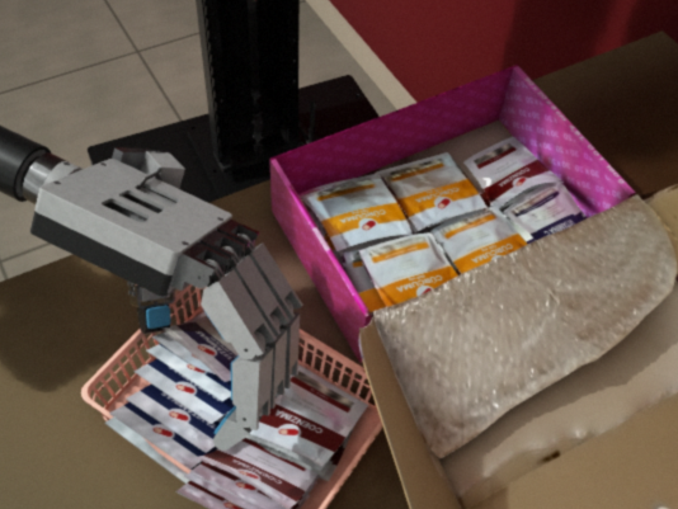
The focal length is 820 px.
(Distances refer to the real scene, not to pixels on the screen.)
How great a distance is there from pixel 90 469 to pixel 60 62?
64.31 inches

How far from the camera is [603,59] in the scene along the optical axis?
1071mm

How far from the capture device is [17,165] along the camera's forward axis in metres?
0.617

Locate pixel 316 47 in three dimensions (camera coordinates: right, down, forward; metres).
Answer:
(-0.059, -0.556, 2.197)

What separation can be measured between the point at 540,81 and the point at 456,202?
0.268 metres

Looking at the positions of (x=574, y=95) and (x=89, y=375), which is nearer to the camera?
(x=89, y=375)

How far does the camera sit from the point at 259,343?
58.3 cm

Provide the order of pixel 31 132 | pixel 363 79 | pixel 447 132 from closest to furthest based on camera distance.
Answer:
pixel 447 132
pixel 31 132
pixel 363 79

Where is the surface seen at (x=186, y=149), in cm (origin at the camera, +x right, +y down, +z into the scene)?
(-27.1, -18.7, 145.5)

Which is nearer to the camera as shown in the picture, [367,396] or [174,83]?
[367,396]

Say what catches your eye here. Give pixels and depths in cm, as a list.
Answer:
- pink plastic basket (318, 502): 70.2 cm
- bubble wrap liner (479, 321): 73.4 cm

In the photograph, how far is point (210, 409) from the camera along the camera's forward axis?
704 millimetres

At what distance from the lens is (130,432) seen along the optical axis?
2.220 ft

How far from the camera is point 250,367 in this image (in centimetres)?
58.8

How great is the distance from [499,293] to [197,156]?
83.2 centimetres

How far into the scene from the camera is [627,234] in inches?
30.96

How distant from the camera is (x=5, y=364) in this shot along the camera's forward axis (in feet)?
2.527

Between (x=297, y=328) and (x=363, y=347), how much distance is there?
60mm
